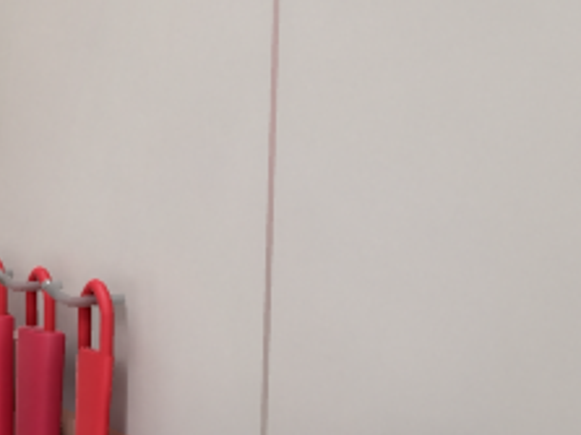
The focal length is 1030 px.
### How far off is point (441, 113) from whoever took this picture? A rough figure will do.
~25 centimeters

### Kindly provide the distance between the red spoon at (89, 433) and the red slotted spatula at (48, 365). A rough figure will do.
~4 centimeters

### In the actual world, point (313, 89) is how far from point (178, 141)? A rough figure will do.
~7 centimeters

### What's the depth of point (74, 352) in this frame? A rough figure will do.
~40 centimeters

### How far is point (225, 282) from me, looking through this camera? A rough figure will do.
~32 centimeters

### What's the distance from my viewpoint to the red slotted spatula at (48, 365)? A rough figure will do.
~39 centimeters

